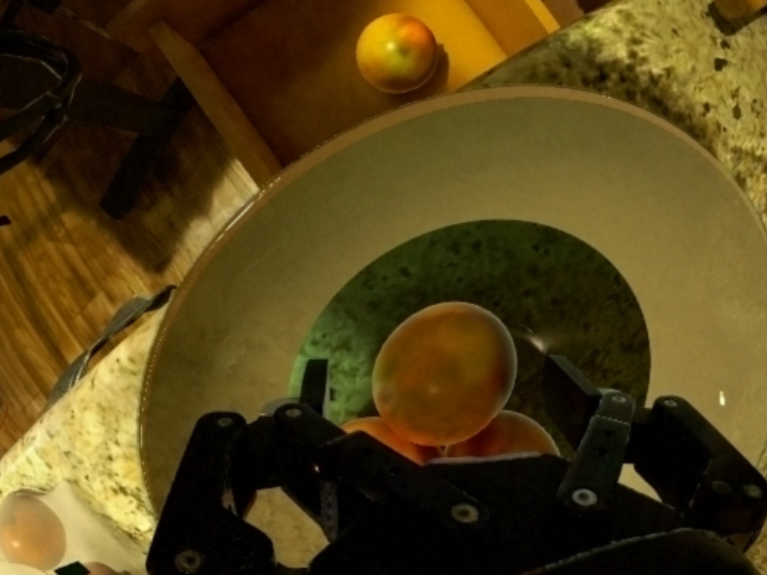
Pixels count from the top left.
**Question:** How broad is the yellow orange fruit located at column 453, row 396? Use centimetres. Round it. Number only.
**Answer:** 6

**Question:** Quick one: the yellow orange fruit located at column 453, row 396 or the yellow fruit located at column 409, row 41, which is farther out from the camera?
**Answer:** yellow fruit

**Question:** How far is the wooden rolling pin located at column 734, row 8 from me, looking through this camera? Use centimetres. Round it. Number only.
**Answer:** 15

